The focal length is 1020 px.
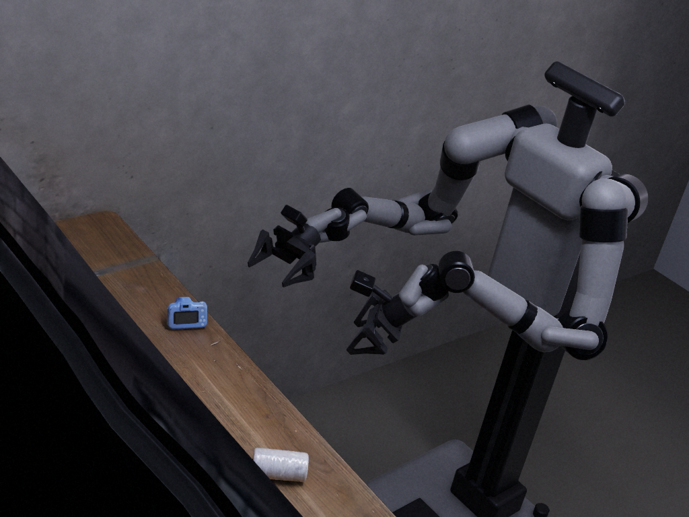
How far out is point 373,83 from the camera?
2.738m

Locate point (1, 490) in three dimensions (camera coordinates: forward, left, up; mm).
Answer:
(1089, 368, -248)

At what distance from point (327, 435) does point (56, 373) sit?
234.9cm

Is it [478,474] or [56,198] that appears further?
[478,474]

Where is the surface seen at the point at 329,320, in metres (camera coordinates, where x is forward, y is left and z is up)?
(3.183, 0.047, -0.195)

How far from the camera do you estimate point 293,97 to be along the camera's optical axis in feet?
8.507

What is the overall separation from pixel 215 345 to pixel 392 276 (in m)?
1.256

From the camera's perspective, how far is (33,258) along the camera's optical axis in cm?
89.7

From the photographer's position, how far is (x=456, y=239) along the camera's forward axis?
3.358 metres

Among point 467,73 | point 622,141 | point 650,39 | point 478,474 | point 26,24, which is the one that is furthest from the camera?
point 622,141

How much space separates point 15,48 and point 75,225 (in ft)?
1.487

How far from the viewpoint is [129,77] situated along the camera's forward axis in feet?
7.445

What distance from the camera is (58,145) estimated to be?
2.253 m

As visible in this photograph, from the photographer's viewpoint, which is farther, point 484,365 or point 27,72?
point 484,365

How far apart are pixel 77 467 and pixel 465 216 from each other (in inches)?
99.54

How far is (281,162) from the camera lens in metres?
2.691

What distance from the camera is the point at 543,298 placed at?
2.200m
